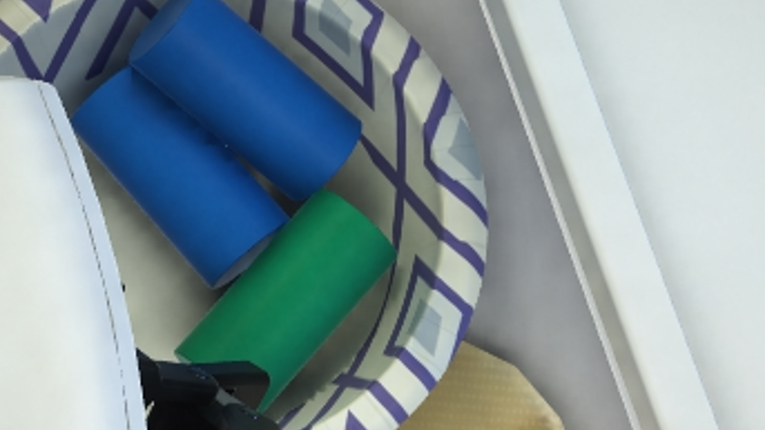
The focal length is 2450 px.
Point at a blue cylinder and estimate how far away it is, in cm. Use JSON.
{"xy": [259, 116], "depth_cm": 63.6}
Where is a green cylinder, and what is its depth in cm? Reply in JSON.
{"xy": [262, 301], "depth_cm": 63.2}
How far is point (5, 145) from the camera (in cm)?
37.5
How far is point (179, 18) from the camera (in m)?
0.625
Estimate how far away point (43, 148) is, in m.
0.377
